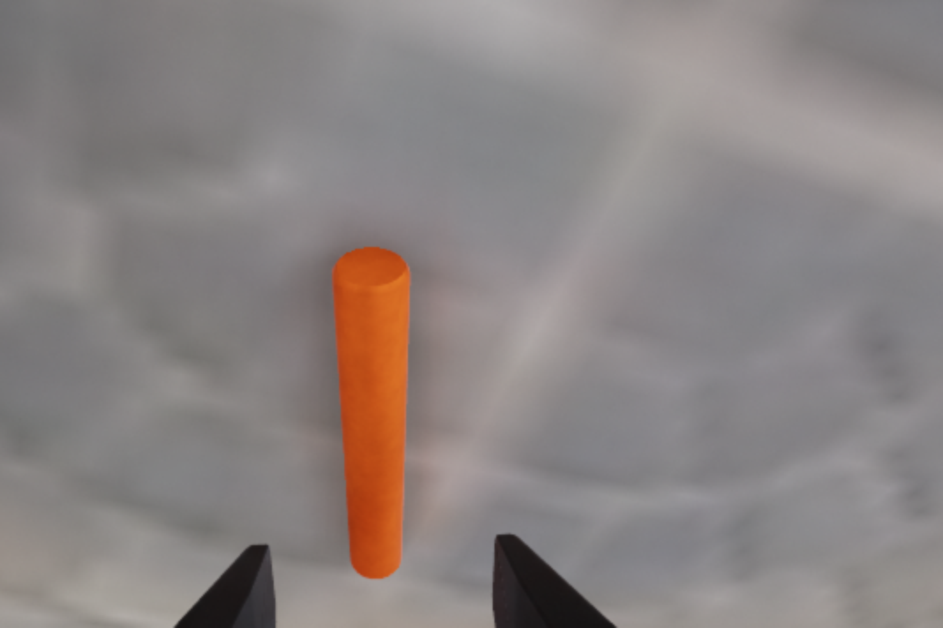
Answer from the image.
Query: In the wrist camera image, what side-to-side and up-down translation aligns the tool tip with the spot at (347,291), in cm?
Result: left: 0.4, up: 4.3
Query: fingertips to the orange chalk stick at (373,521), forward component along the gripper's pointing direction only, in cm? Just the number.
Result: 1.9
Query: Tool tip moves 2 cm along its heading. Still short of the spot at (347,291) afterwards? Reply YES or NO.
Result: NO
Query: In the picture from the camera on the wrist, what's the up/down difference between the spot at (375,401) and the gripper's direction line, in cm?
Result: up: 2.3
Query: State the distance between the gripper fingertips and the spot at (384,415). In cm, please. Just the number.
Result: 2.3
